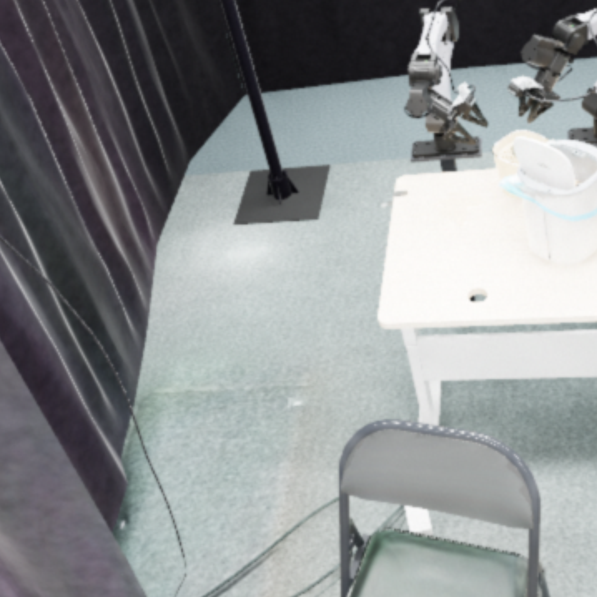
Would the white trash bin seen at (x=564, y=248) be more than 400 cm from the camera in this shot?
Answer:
nope
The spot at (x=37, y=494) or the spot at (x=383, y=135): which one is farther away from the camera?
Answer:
the spot at (x=383, y=135)
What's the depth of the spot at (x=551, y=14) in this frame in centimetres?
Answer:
423 cm
